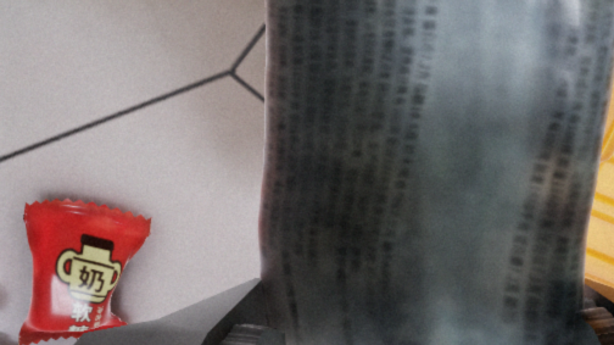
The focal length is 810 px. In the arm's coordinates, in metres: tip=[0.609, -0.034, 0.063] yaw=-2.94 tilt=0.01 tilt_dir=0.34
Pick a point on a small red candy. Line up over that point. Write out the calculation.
Small red candy: at (82, 287)
Going straight down, the gripper lands at: (409, 151)
Error right in the image ≈ -0.081 m
Error up in the image ≈ -0.031 m
Image right, in the arm's axes = (cos(yaw), sin(yaw)) = (cos(-2.94), sin(-2.94)) = (-0.980, -0.200)
Image up, in the arm's axes = (-sin(yaw), cos(yaw)) = (0.200, -0.980)
Move = error right · image right + error up · image up = -0.081 · (-0.980, -0.200) + (-0.031) · (0.200, -0.980) = (0.073, 0.047) m
New position = tip + move = (0.609, -0.034) + (0.073, 0.047) = (0.682, 0.013) m
Distance to move = √(0.073² + 0.047²) = 0.087 m
Lined up before the move (within 0.02 m)? 0.087 ≥ 0.02, so no
